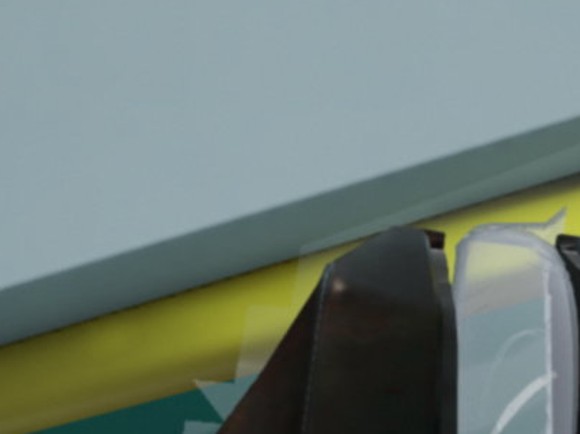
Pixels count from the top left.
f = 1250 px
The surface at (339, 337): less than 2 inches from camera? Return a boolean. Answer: false
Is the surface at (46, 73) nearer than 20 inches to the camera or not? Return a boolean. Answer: true
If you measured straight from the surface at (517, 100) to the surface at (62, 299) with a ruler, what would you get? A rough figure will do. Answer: approximately 4 inches
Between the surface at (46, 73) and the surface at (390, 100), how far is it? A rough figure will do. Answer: approximately 3 inches
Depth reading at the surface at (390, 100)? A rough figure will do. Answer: approximately 9 inches
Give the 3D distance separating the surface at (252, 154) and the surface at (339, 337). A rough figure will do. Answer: approximately 6 inches
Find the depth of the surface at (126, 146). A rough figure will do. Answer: approximately 9 inches
